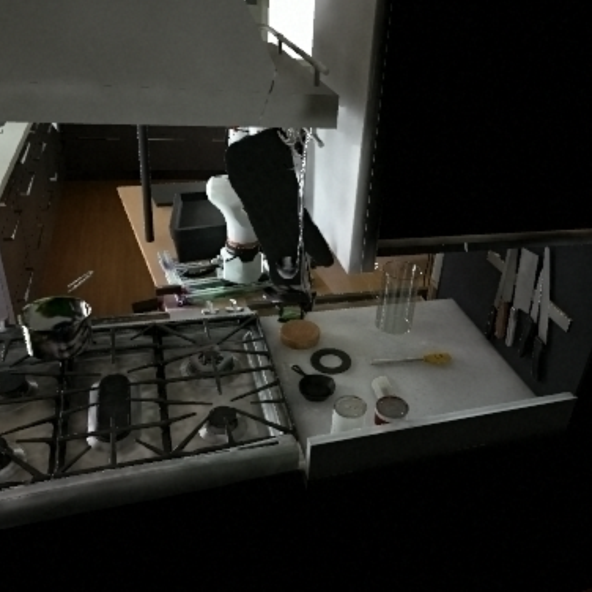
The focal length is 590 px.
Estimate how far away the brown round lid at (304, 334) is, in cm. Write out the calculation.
Physical size ≈ 10.9 cm
Edge pixels: (280, 334), (319, 334)
Size in pixels = 319 - 280 = 39 px
Distance = focal length * physical size / size in pixels = 590 * 10.9 / 39 = 164.9 cm
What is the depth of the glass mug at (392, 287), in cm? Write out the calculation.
Physical size ≈ 22.3 cm
Edge pixels: (384, 332), (397, 260)
Size in pixels = sqrt((397 - 384)^2 + (332 - 260)^2) = 73 px
Distance = focal length * physical size / size in pixels = 590 * 22.3 / 73 = 180.2 cm
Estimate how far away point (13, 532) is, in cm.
111.8
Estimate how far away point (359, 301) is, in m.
2.08
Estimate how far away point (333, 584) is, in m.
1.50
